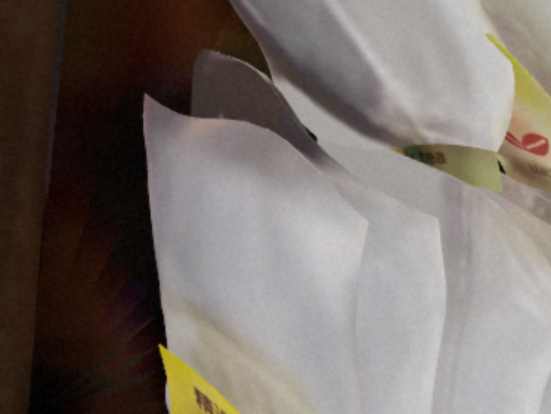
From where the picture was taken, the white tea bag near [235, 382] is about 140 millimeters away.
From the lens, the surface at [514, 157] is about 130 millimeters away.
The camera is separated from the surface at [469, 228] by 121 millimeters.
